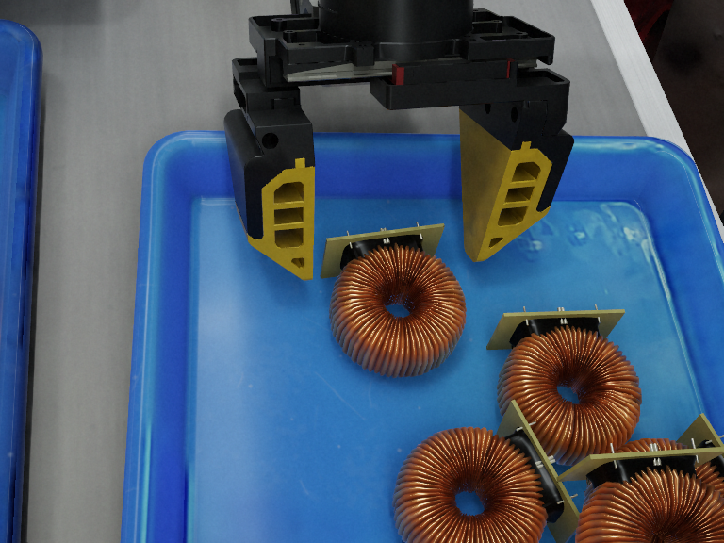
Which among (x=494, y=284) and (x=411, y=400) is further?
(x=494, y=284)

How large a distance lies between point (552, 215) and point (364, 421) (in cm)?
14.1

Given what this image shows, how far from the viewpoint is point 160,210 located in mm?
392

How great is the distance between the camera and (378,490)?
14.18 inches

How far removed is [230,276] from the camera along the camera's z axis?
0.41 m

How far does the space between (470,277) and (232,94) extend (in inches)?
5.92

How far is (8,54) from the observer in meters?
0.43

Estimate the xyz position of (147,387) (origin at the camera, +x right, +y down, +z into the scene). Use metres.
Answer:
(-0.078, 0.042, 0.346)

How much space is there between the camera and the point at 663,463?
1.047 ft

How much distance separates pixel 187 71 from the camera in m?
0.47

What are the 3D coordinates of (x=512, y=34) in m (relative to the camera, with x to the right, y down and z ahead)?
(0.054, -0.085, 0.343)

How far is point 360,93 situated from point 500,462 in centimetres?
21.4

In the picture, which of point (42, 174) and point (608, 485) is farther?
point (42, 174)

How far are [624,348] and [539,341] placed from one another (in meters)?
0.06

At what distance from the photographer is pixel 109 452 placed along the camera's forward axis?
35.9 centimetres

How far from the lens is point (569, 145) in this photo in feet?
1.19

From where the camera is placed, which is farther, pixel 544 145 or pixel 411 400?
pixel 411 400
